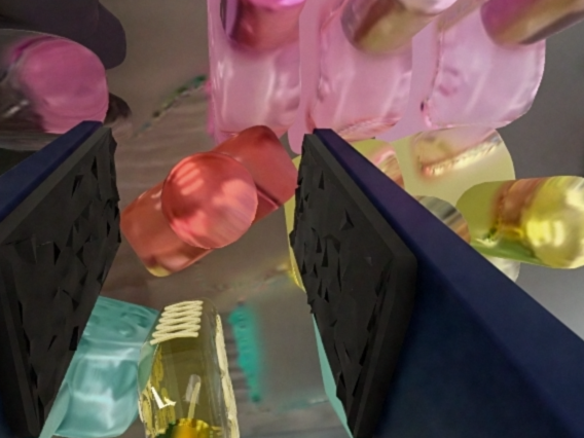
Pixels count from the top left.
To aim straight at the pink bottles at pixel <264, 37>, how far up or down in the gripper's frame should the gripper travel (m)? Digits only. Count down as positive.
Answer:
-0.027
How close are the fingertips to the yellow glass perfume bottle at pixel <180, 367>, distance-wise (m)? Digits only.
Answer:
0.067
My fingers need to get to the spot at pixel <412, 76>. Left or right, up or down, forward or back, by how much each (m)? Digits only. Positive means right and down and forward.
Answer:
0.074, -0.012, 0.083
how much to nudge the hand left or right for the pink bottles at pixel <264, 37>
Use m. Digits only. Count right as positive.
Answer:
0.015
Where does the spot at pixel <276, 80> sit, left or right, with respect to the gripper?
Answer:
right
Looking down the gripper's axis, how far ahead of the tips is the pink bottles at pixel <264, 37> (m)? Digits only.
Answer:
0.038
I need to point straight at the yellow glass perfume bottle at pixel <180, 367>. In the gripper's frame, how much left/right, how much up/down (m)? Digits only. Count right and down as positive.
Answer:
-0.010, 0.064
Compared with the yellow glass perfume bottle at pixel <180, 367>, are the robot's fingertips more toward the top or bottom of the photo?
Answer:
top
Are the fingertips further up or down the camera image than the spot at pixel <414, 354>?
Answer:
up
